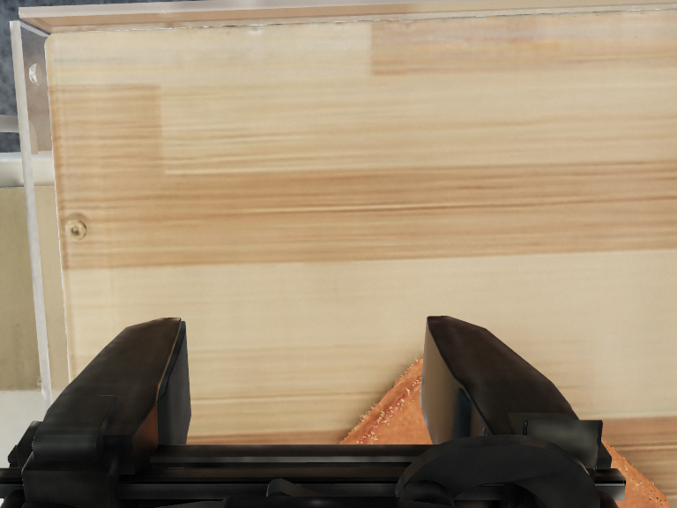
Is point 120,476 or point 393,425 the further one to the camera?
point 393,425

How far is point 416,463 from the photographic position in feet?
0.363

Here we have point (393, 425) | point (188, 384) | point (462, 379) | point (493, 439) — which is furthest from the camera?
point (393, 425)

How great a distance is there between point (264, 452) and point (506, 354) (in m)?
0.051

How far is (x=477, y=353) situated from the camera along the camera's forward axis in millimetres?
147

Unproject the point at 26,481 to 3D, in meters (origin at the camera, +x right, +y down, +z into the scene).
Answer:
(-0.047, 0.034, 0.110)

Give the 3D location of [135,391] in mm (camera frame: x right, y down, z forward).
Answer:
(-35, 23, 127)

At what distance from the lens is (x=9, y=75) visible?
0.738 metres

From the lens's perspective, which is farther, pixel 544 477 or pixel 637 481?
pixel 637 481

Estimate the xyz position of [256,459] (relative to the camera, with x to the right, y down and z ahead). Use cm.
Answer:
(-1.3, 3.4, 12.4)

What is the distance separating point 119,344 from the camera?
0.477 ft

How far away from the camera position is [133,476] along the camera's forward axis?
11.7 cm

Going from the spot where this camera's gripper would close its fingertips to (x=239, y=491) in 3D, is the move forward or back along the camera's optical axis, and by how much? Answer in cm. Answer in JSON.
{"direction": "back", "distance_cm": 4.7}

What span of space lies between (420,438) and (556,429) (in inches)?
5.50

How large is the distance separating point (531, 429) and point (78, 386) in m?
0.076

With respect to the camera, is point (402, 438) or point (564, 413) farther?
point (402, 438)

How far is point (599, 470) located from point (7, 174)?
27.5 centimetres

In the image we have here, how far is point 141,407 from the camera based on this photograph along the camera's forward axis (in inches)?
4.80

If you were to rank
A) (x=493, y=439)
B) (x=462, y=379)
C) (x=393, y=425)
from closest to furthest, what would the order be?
(x=493, y=439)
(x=462, y=379)
(x=393, y=425)

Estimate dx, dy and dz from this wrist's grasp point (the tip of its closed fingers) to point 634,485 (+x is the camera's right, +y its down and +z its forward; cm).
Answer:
(10.7, 5.6, 9.9)

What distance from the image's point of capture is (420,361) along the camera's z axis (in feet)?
0.842

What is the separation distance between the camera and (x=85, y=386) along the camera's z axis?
12.9 centimetres

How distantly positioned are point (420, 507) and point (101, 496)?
47mm

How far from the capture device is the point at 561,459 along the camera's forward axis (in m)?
0.110

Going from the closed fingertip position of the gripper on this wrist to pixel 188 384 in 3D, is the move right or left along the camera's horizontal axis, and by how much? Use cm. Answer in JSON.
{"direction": "left", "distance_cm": 2.5}

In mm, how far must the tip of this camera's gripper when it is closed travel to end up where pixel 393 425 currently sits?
94

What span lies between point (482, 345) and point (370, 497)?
5.5cm
